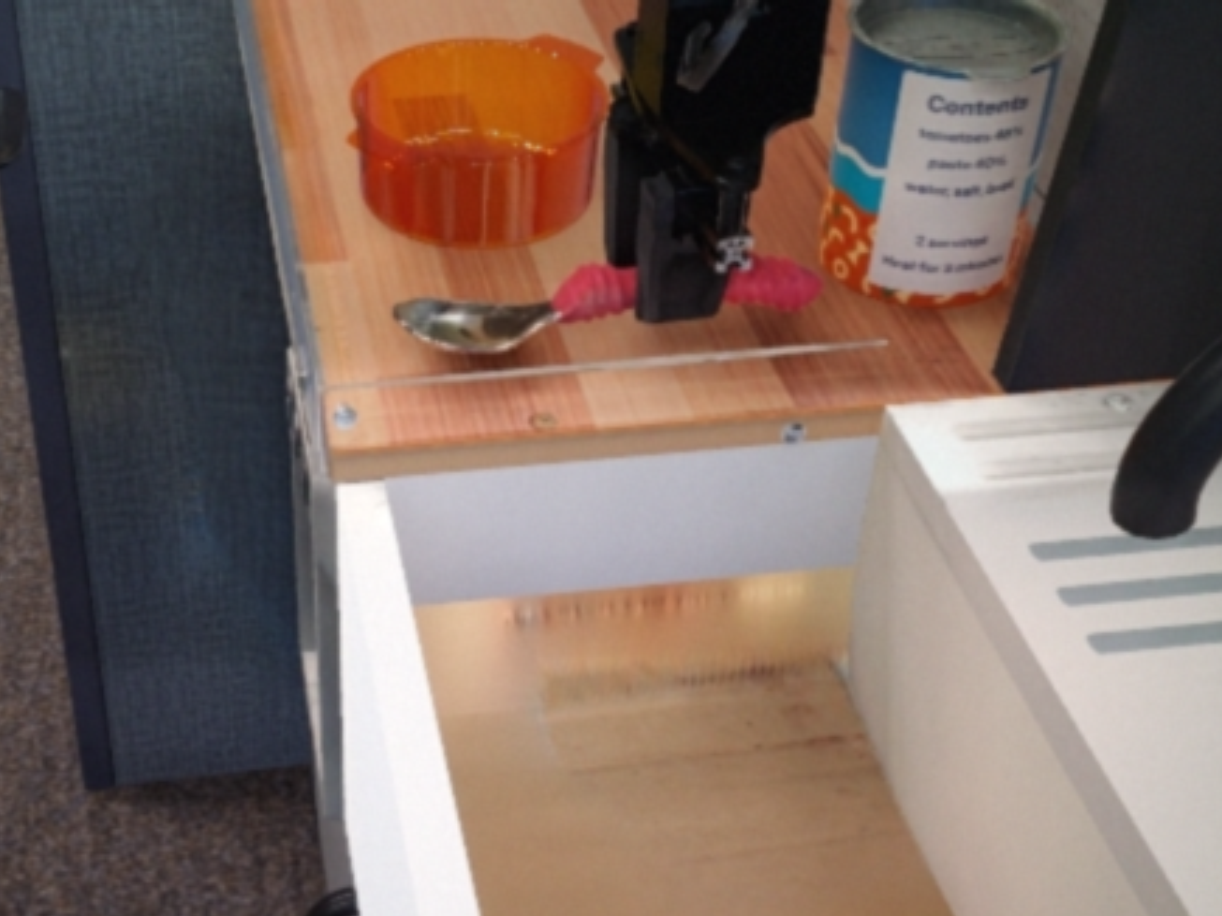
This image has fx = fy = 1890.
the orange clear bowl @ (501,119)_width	3 inches
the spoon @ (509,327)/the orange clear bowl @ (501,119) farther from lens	the orange clear bowl
